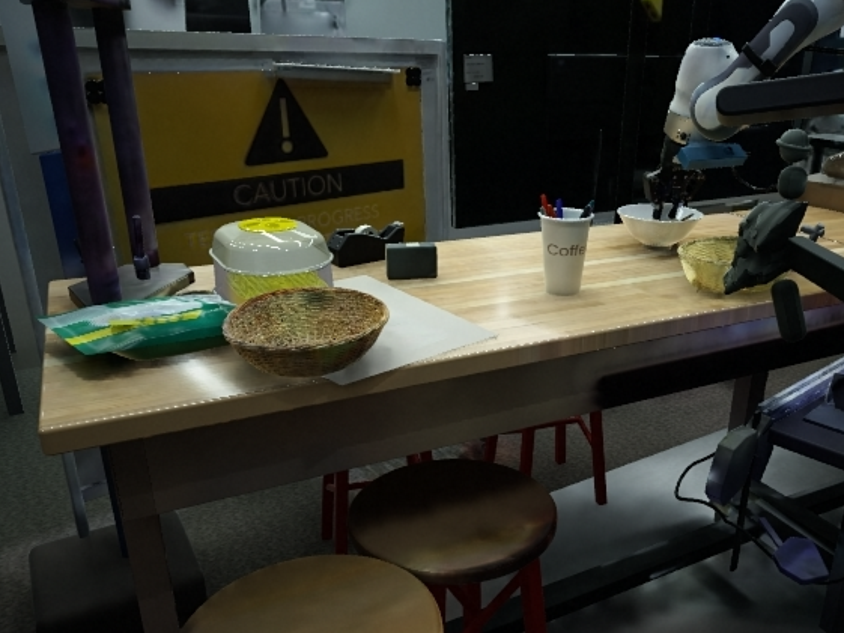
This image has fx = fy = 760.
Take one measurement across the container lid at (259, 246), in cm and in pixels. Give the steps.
Real size ≈ 18.5 cm
Opposite edges: (212, 246), (327, 246)
Apparent size = 327 − 212 = 115 px
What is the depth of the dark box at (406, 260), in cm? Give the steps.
Real size ≈ 9.1 cm
Opposite edges: (385, 262), (437, 259)
Apparent size = √((437 − 385)² + (262 − 259)²) = 52 px
Distance = focal length × real size ÷ apparent size = 760 × 9.1 ÷ 52 = 133.0 cm
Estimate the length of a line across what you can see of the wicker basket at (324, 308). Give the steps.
Real size ≈ 19.4 cm
Opposite edges: (223, 331), (382, 331)
Apparent size = 382 − 223 = 159 px
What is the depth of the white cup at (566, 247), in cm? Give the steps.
Real size ≈ 15.0 cm
Opposite edges: (566, 209), (566, 296)
Apparent size = 296 − 209 = 87 px
Distance = focal length × real size ÷ apparent size = 760 × 15.0 ÷ 87 = 131.0 cm
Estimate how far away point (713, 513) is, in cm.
234.2
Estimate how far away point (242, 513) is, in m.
2.29
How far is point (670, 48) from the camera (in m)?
2.80
